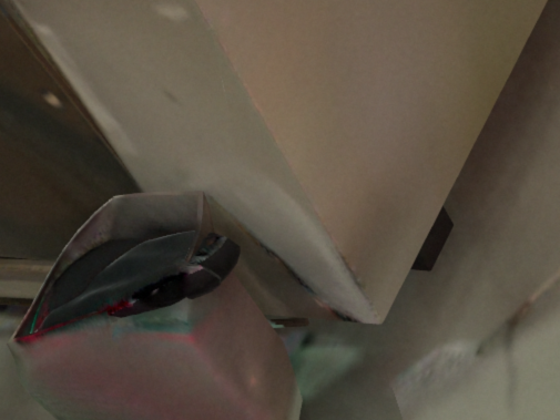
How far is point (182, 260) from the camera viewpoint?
123.6cm

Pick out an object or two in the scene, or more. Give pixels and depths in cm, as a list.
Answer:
- pink pouch (187, 376): 126.2 cm
- black liner (155, 275): 121.6 cm

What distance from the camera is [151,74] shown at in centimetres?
118.4

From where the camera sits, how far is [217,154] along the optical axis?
1.228 metres

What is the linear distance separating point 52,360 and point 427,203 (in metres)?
0.356

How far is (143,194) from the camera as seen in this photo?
1283 millimetres

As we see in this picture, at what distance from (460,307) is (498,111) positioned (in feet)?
0.855

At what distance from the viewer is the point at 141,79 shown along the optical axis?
3.918ft

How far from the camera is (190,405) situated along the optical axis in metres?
1.276

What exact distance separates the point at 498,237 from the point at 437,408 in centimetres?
19.8

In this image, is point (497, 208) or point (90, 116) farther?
point (497, 208)

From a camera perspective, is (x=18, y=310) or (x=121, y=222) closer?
(x=121, y=222)

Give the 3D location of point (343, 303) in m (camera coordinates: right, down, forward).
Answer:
(0.053, 0.079, 1.318)

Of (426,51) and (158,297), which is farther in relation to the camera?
(426,51)

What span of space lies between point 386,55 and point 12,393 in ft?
1.993

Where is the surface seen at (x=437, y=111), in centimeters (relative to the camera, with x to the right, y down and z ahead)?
(13.9, -8.7, 137.1)

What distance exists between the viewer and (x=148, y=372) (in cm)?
125.5

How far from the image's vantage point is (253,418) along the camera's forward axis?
4.245ft
